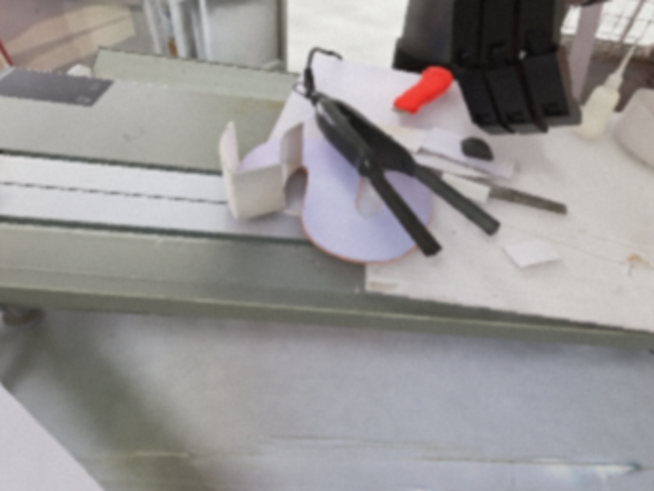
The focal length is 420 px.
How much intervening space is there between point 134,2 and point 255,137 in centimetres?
97.9

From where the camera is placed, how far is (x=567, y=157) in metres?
0.494

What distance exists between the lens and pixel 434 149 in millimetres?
475

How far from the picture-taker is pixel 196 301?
30.5 cm

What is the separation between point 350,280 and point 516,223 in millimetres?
186

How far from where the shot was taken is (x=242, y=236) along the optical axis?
0.385 m

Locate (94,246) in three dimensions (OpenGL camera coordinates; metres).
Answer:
(-0.179, 0.002, -0.365)

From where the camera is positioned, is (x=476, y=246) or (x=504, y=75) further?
(x=476, y=246)

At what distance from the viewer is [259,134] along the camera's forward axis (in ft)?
1.594

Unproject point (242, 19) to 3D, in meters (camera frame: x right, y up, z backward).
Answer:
(-0.287, 0.797, -1.487)

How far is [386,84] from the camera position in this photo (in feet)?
1.911

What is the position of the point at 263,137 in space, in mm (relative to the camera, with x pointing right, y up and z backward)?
(-68, 123, -481)

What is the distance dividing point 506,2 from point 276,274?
0.293 m

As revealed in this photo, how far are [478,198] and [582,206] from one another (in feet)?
0.416

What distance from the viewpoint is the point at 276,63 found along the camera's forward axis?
5.635 feet

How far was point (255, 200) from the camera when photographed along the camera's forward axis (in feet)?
1.227

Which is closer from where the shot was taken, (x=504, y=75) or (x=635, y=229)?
(x=504, y=75)

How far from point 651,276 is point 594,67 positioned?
1.192 metres

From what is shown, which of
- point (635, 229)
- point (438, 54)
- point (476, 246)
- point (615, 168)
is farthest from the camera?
point (438, 54)

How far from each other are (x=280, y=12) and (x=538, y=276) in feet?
5.217

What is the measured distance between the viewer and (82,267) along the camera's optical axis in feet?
1.152

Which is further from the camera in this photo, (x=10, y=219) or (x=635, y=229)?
(x=635, y=229)

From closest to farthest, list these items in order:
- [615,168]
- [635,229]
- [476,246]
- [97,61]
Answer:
[476,246] < [635,229] < [615,168] < [97,61]
